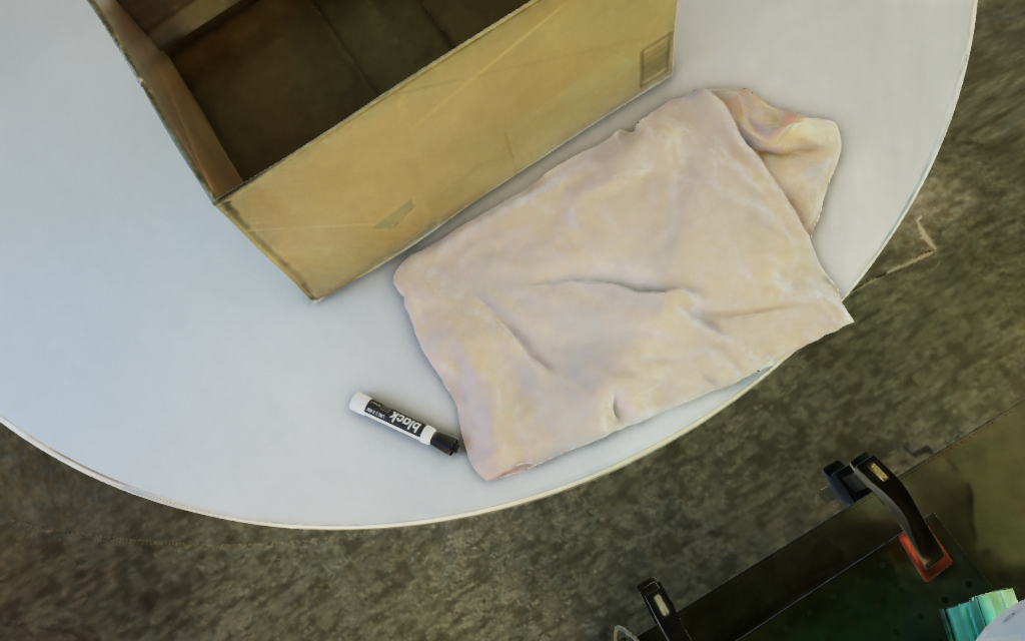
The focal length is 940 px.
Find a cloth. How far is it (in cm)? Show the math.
Pixel: (610, 235)
Opposite edges: (434, 368), (829, 181)
Size in pixels = sqrt((829 - 434)^2 + (368 - 181)^2) = 437 px
Physical size ≈ 44.5 cm
Distance = focal length * physical size / size in pixels = 940 * 44.5 / 437 = 95.7 cm
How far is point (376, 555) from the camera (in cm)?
162.4
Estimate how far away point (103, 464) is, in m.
0.979
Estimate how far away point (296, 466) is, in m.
0.954
